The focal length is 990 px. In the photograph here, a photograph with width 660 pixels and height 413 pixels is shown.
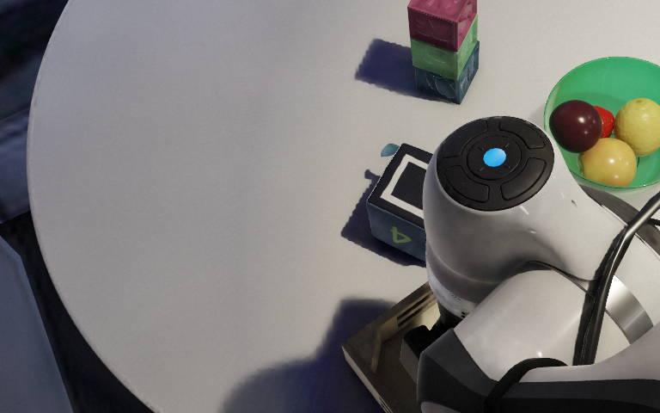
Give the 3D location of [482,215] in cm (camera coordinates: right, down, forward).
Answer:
(9.0, 0.5, 58.2)

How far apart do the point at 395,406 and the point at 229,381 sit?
183mm

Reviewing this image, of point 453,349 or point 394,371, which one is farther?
point 394,371

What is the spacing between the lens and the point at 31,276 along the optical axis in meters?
2.283

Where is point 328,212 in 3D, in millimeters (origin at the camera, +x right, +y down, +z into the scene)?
(-1, 6, 1077)

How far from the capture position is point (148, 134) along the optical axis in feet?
3.758

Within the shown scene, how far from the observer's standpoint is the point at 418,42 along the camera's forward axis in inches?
41.05

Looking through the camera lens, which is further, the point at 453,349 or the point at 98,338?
the point at 98,338

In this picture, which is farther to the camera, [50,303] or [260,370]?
[50,303]

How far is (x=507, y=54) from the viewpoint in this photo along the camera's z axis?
1.138 metres

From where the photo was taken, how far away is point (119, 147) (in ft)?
3.747

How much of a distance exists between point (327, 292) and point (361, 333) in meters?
0.091

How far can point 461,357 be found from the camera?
0.578 m

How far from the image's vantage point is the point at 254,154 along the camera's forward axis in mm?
1118

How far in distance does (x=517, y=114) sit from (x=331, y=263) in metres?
0.268

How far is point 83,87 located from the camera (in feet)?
3.885

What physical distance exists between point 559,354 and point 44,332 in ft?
5.938
